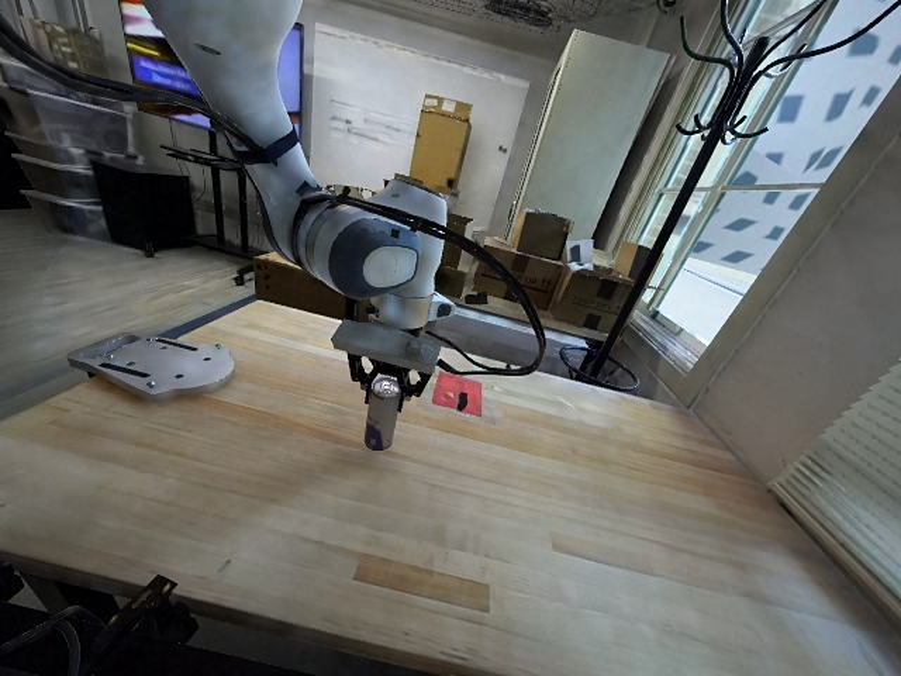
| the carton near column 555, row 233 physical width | 28.5 centimeters |
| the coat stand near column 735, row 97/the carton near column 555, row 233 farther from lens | the carton |
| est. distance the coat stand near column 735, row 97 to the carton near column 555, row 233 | 76.1 centimeters |
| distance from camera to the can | 52.4 centimeters |
